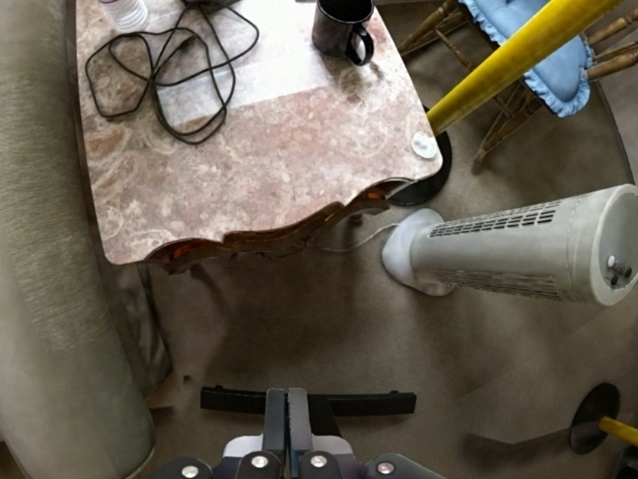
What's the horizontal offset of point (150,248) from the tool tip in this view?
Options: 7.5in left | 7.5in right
7.5in left
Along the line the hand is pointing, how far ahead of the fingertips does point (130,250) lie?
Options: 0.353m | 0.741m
0.353m
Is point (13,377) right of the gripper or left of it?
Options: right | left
left
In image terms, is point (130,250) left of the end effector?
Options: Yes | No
Yes
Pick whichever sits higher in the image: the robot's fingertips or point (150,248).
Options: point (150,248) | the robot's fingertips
point (150,248)
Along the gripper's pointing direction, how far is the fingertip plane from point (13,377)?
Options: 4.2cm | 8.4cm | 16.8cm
16.8cm
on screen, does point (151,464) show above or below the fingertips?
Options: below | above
below
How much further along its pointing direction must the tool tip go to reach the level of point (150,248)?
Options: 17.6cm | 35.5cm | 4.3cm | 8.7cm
35.5cm
